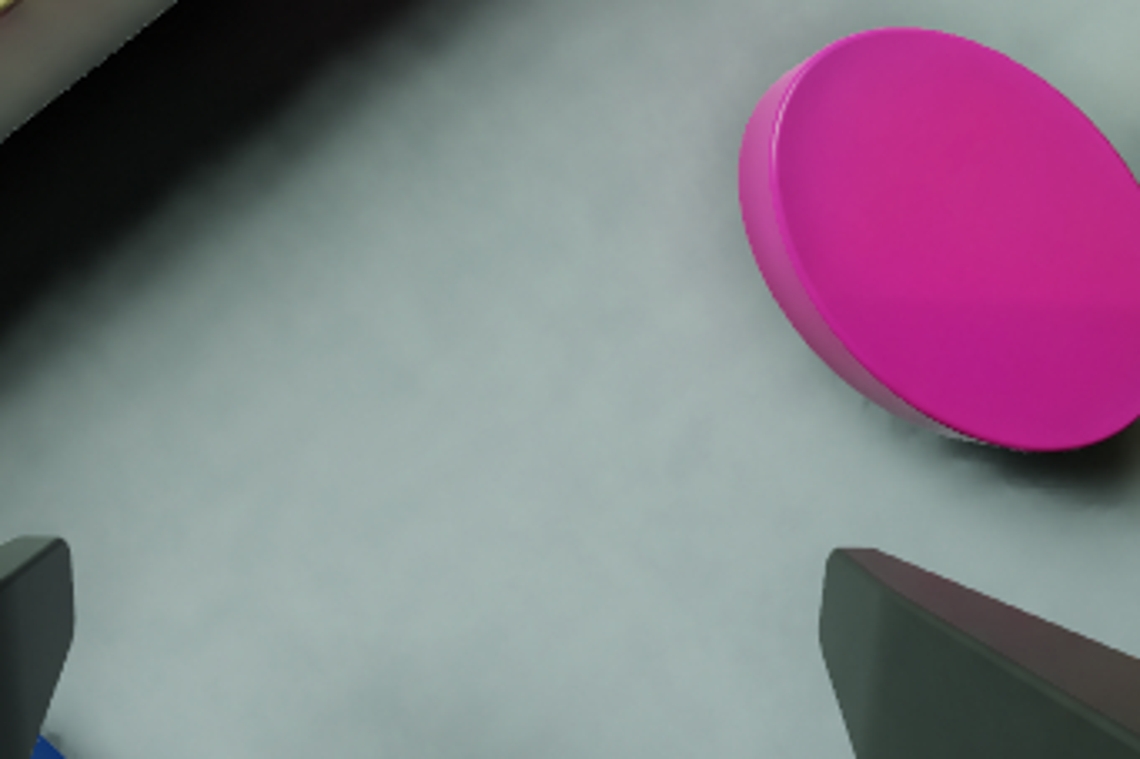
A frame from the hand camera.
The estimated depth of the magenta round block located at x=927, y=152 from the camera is 5 inches.
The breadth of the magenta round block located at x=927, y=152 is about 2 inches.
